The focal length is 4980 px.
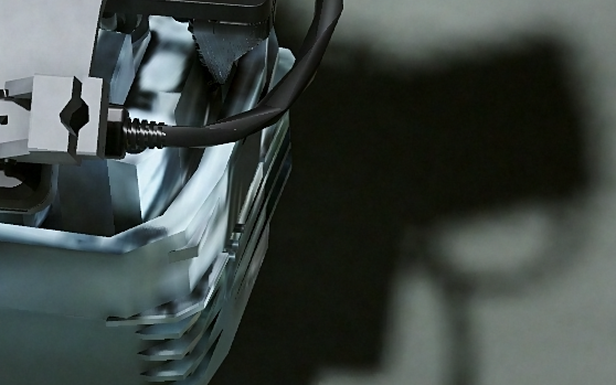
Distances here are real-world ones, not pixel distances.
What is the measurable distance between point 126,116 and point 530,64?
1.188 feet

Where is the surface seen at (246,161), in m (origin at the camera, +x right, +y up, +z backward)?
(-0.017, 0.009, -1.389)

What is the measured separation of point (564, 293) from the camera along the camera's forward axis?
1.561 metres

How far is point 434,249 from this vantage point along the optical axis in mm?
1574

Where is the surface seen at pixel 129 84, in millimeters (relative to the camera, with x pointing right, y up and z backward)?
(-50, 31, -1403)

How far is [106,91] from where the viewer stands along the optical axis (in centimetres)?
124.8

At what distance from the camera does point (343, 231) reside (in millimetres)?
1580

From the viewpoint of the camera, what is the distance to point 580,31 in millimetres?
1625

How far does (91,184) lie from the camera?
1.366 metres

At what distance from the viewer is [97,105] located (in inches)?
48.78

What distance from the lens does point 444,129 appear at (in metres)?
1.603

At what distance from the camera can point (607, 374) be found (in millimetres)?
1542

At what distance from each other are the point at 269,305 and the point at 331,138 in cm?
6.9

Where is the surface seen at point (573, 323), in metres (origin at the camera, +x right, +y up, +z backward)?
(0.083, -0.041, -1.554)

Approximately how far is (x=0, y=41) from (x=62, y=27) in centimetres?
1.6

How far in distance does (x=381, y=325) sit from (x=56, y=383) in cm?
17.7
